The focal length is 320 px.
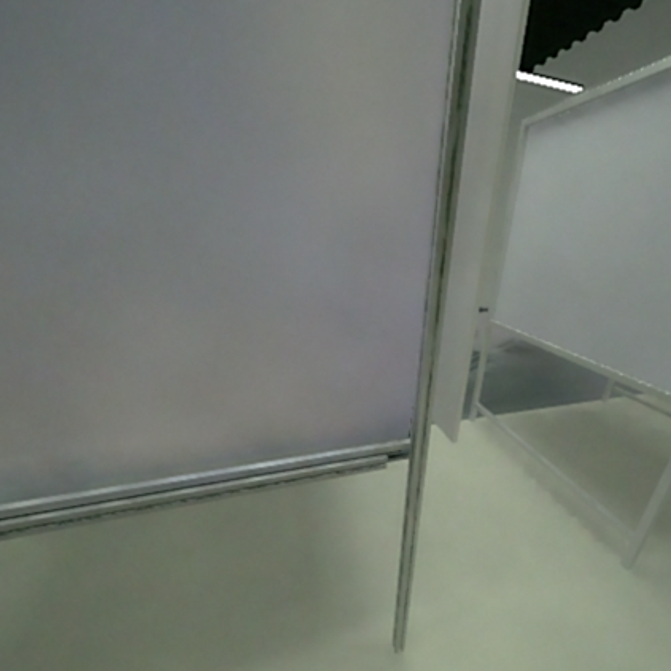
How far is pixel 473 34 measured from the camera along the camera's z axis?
0.432 meters

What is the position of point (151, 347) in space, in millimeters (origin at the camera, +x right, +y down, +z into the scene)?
(-258, 28, 531)

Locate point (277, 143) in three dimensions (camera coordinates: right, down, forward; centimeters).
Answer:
(-6.5, -25.0, 48.6)

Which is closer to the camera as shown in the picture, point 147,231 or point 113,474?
point 147,231

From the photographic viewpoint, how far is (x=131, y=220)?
1.593ft

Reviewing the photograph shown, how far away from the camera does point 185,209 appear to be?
19.33 inches

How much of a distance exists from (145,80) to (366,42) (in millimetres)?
276

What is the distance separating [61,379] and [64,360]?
30 mm

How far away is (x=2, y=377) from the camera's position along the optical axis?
1.681ft

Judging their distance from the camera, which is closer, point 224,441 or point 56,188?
point 56,188

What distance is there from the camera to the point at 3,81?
43.7cm

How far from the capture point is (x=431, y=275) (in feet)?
1.708

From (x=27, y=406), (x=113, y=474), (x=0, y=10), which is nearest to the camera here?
(x=0, y=10)

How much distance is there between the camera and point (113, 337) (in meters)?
0.520

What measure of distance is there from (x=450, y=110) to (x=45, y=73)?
0.465 meters

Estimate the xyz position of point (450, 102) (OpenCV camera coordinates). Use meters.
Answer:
(0.167, -0.309, 0.451)

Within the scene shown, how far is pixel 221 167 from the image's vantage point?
485 mm

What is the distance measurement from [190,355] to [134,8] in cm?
40.0

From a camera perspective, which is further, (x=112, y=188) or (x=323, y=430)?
(x=323, y=430)

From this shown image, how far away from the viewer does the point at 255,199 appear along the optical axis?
1.640 feet

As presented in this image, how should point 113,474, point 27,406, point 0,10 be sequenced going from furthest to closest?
point 113,474, point 27,406, point 0,10

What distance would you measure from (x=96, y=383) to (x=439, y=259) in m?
0.550

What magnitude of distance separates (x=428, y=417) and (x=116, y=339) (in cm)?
52.1
